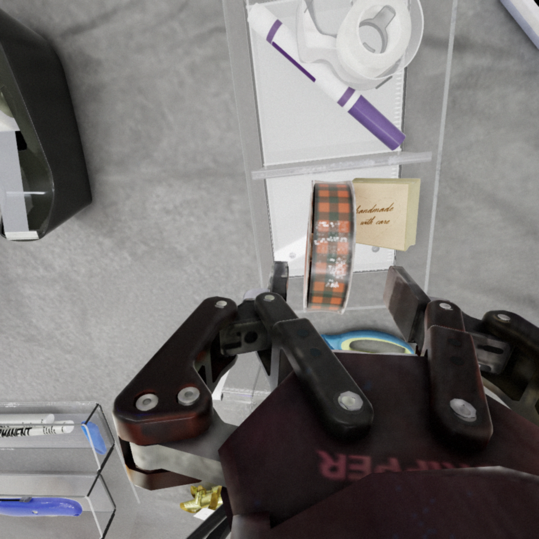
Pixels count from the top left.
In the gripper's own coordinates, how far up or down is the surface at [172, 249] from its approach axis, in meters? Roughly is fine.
Down by 0.03 metres.
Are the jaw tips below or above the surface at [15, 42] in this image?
Below.
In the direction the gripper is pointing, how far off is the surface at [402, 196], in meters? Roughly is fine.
0.07 metres.
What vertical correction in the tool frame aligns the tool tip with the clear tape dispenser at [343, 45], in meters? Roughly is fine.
Up by 0.13 metres.
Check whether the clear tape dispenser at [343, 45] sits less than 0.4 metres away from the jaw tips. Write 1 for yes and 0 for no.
1
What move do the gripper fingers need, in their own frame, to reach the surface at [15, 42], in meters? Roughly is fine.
Left by 0.20 metres, up by 0.13 metres, forward by 0.07 metres.
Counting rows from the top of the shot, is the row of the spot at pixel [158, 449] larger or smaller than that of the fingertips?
Larger.
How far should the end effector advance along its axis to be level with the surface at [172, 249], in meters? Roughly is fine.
0.12 metres.
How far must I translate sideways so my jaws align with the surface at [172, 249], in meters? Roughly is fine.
Left by 0.14 metres.
